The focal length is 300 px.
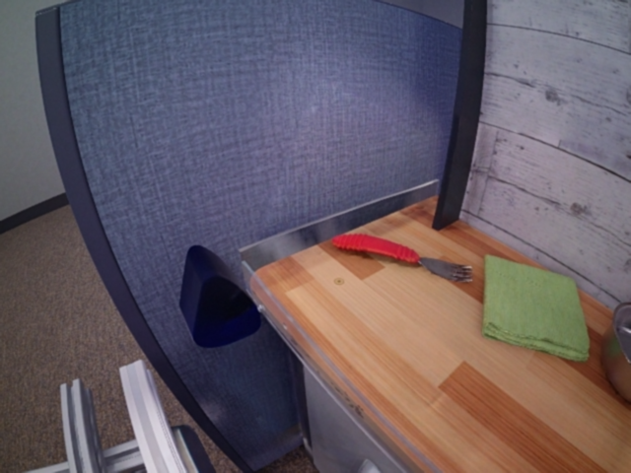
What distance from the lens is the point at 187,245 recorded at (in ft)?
0.796

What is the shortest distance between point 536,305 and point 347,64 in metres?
0.286

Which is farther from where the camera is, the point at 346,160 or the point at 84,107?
the point at 346,160

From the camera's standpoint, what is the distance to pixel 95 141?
164 millimetres

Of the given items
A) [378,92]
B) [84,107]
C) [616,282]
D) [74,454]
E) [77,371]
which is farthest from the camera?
[77,371]

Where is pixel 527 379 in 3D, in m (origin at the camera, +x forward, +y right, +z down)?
(0.149, 0.145, 0.098)

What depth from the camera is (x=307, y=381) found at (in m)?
0.275

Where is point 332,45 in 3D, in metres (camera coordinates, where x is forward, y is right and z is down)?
(0.246, 0.017, -0.185)

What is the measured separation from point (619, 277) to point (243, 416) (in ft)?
1.666

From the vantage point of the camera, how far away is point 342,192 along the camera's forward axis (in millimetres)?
330

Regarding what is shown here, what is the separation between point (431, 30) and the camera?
0.312 m

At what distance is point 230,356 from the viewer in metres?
0.322

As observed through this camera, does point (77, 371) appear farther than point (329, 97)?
Yes

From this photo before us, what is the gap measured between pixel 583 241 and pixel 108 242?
1.377ft

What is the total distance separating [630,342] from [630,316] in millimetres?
24

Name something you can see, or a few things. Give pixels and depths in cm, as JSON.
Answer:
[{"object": "fork", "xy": [391, 247], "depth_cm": 25.9}, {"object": "folded cloth", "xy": [535, 317], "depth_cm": 18.5}]

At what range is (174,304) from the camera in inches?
9.98

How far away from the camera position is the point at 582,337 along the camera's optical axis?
0.159m
